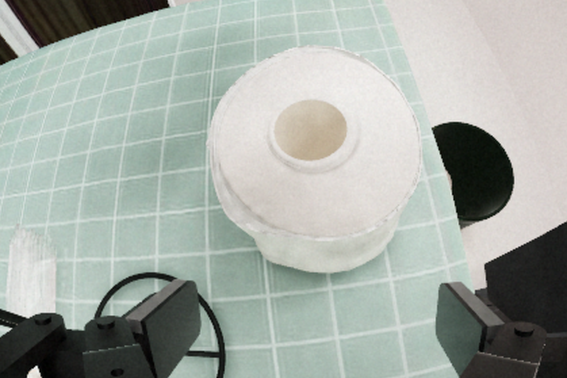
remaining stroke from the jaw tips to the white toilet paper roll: 2.4 inches
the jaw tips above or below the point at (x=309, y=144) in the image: Below
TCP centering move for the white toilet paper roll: Left 0.3 inches; up 1.7 inches
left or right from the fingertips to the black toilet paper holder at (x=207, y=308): Left
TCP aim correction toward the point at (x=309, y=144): Left 0.4 inches; up 2.5 inches
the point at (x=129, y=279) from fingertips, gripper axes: Left 6.5 inches; down 1.9 inches; forward 4.9 inches
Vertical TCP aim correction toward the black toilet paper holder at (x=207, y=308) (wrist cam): Down
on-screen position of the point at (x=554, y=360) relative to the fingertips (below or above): Below
